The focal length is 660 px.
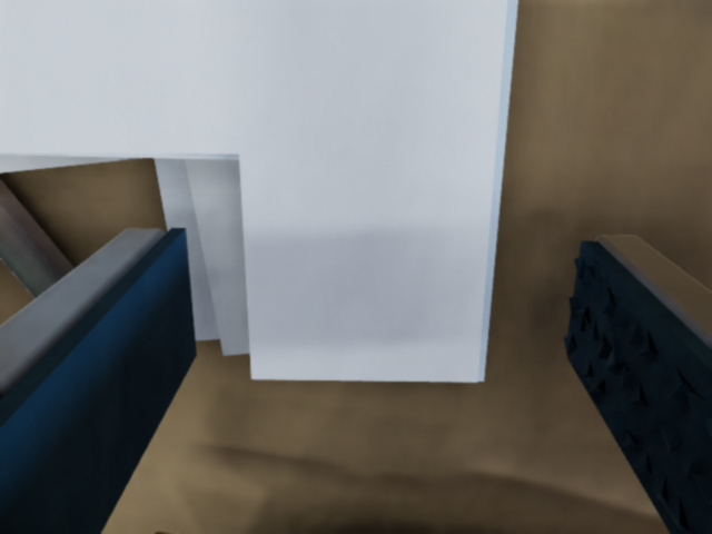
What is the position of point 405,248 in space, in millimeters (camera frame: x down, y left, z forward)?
(-3, -8, 103)

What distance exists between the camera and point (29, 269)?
4.90 inches

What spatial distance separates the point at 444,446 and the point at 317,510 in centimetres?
3.4

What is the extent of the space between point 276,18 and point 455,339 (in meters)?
0.056

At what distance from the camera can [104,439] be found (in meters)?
0.065

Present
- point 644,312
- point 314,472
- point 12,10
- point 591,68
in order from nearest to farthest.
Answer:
point 644,312, point 12,10, point 591,68, point 314,472

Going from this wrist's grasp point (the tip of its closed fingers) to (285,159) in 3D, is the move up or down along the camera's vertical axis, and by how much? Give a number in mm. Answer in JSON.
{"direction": "up", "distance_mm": 20}

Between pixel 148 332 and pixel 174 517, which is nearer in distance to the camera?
pixel 148 332

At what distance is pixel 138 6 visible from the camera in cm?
9.2

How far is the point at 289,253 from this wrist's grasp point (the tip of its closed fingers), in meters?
0.017

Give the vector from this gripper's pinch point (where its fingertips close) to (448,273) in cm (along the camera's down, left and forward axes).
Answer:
(-0.3, -1.1, 0.8)

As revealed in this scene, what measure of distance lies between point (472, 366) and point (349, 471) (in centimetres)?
5.3

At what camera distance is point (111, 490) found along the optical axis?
0.222ft

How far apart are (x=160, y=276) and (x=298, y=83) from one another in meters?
0.034

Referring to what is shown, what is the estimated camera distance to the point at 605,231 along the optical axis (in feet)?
0.416

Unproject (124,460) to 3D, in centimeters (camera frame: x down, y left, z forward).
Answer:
(2.1, 2.5, 7.1)

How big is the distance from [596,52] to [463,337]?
0.181 feet

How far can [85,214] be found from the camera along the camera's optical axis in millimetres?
130

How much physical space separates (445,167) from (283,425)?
74 millimetres

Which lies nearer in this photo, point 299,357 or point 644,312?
point 644,312

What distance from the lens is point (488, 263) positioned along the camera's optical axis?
0.106 metres

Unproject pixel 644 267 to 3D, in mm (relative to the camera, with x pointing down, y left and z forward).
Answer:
(0, -35, 80)

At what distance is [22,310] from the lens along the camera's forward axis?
67mm

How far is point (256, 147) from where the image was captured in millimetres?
98

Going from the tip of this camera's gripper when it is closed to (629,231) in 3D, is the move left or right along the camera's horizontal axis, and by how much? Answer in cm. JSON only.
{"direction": "right", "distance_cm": 4.9}

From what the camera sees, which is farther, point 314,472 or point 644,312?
point 314,472

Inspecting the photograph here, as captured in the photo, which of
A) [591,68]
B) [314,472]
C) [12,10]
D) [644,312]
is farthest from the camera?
[314,472]
